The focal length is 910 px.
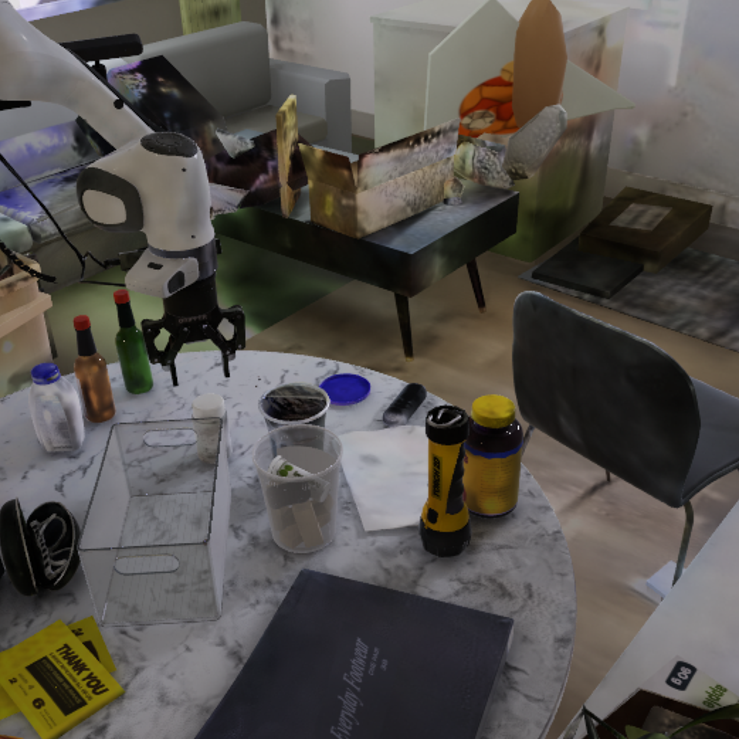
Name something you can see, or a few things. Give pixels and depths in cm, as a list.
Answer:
- clear storage container (138, 490): 127.5 cm
- yellow pack (53, 708): 97.4 cm
- chair (637, 403): 159.6 cm
- glasses (56, 563): 113.1 cm

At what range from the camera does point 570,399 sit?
68.16 inches

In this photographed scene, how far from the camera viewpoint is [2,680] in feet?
3.302

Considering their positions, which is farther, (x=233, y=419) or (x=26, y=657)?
(x=233, y=419)

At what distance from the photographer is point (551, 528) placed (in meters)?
1.212

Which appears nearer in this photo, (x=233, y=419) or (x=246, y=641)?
(x=246, y=641)

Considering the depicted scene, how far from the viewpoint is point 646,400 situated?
5.183 ft

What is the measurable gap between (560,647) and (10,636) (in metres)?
0.650

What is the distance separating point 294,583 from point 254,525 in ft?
0.493

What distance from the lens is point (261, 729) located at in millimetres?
924

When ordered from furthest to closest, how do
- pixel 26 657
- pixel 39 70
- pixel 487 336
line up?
pixel 487 336 > pixel 39 70 > pixel 26 657

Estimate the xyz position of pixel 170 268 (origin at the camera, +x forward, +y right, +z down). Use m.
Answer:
(1.139, -0.251, -0.127)

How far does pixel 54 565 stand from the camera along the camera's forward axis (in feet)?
3.709

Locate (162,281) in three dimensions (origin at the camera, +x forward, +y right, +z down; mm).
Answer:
(1125, -259, -110)

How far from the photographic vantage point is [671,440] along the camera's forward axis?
160.5cm

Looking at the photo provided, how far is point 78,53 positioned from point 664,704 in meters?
1.459

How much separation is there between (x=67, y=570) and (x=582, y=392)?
0.981 meters

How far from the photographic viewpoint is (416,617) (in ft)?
3.431
